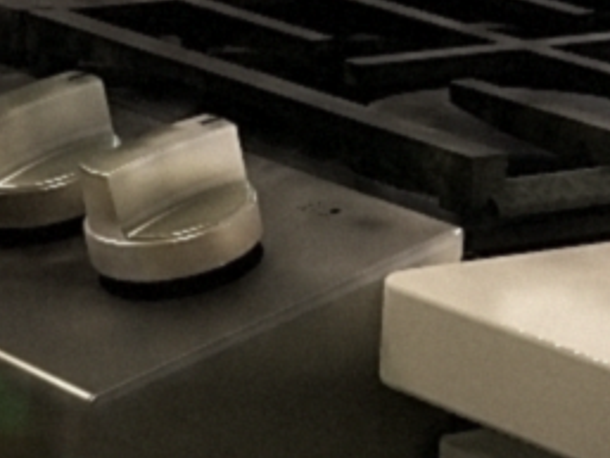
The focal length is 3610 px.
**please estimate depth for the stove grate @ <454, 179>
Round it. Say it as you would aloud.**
one hundred eight centimetres

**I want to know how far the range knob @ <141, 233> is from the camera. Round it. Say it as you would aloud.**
one hundred four centimetres

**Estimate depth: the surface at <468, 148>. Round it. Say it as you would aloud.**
one hundred nine centimetres

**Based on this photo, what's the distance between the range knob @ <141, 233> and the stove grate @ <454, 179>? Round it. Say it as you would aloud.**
ten centimetres

